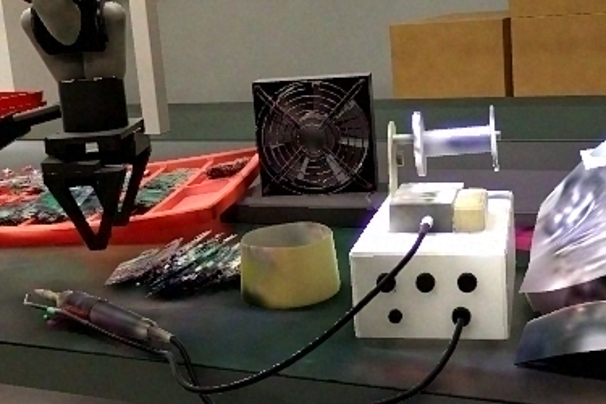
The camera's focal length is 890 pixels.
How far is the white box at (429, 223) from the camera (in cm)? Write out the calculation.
True span ≈ 10.6 cm
Edges: (370, 223), (513, 223)
Span in the image = 513 − 370 = 143 px
Depth = focal length × true span / span in the image = 890 × 10.6 / 143 = 66.0 cm
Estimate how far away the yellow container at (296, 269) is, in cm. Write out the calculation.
True span ≈ 7.7 cm
Edges: (240, 271), (335, 260)
Span in the image = √((335 − 240)² + (271 − 260)²) = 96 px
Depth = focal length × true span / span in the image = 890 × 7.7 / 96 = 71.4 cm
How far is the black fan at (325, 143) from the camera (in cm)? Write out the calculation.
True span ≈ 13.3 cm
Edges: (257, 148), (376, 141)
Span in the image = √((376 − 257)² + (148 − 141)²) = 119 px
Depth = focal length × true span / span in the image = 890 × 13.3 / 119 = 99.5 cm
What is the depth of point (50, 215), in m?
0.982
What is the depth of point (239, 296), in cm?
74.2
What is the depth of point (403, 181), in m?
1.019
